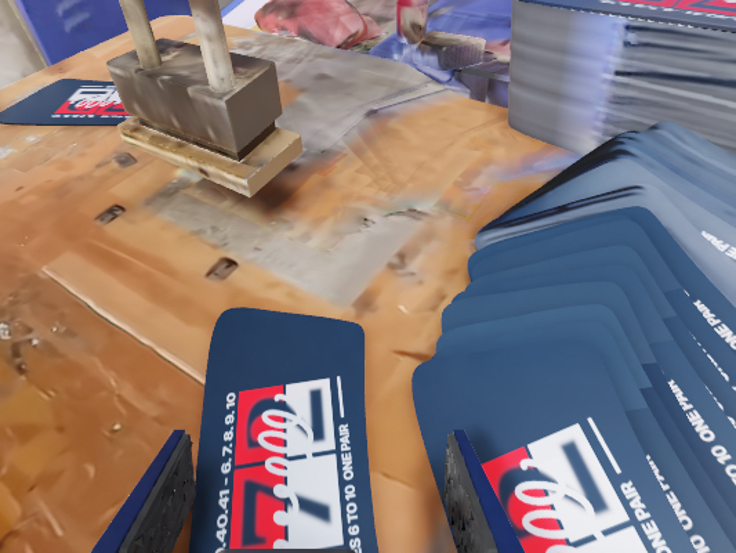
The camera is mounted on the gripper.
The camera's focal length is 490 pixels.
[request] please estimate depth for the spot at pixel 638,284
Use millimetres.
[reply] 240 millimetres
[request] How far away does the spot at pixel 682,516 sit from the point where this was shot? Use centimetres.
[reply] 17.7 centimetres
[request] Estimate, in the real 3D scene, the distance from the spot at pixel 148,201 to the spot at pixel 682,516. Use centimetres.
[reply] 35.1 centimetres
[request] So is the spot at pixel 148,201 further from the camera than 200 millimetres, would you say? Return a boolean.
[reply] true
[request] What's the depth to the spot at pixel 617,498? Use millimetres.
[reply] 185 millimetres
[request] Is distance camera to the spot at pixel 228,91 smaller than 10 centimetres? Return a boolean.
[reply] false
